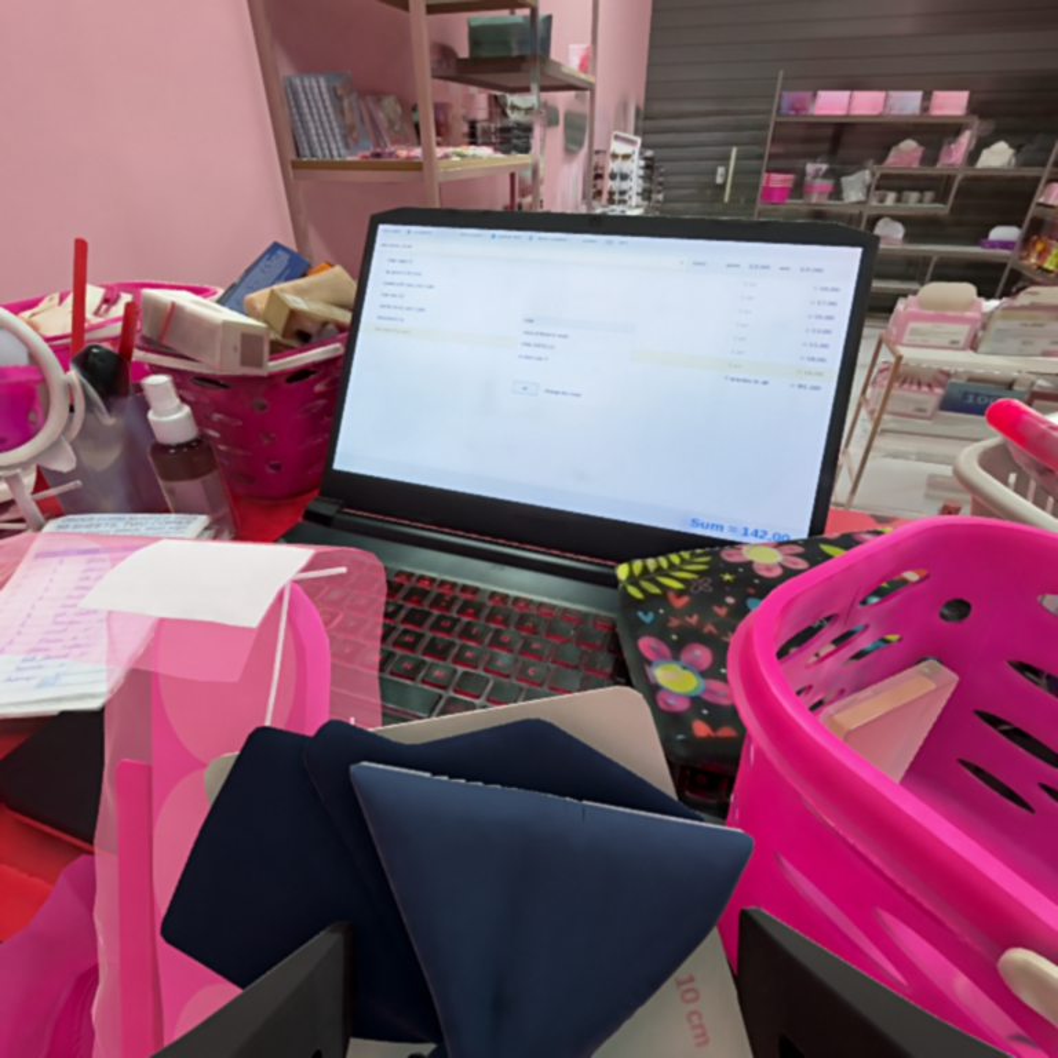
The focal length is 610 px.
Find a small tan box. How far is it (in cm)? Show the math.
Position in the image: (301, 313)
Edges: (299, 341), (311, 300)
Size in pixels = √((311 - 299)² + (341 - 300)²) = 43 px
True size ≈ 3.5 cm
Depth = focal length × true size / size in pixels = 610 × 3.5 / 43 = 49.7 cm
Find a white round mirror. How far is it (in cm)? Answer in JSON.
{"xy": [26, 424], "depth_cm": 37.0}
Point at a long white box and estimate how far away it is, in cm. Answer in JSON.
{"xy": [211, 335], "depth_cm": 40.6}
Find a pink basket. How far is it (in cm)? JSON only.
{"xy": [294, 396], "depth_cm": 48.3}
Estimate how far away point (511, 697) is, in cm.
31.4
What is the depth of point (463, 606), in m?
0.374
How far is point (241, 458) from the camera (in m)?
0.497
